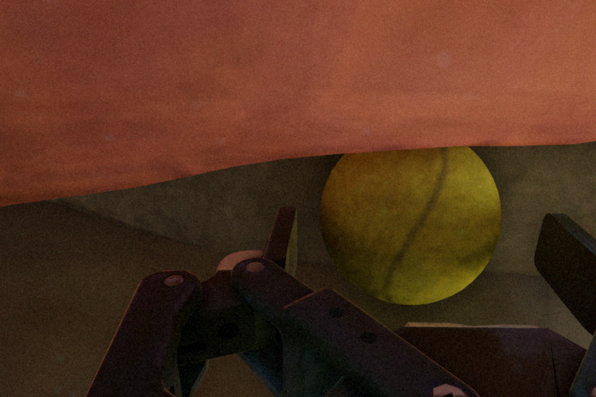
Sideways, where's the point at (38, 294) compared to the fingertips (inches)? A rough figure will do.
left 6
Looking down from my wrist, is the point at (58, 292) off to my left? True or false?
true
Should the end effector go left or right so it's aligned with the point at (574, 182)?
right
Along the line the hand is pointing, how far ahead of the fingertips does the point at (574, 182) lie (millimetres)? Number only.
7
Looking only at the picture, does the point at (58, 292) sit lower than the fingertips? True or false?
true
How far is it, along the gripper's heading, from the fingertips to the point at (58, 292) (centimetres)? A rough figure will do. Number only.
1
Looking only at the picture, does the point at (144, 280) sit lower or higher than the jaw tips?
lower
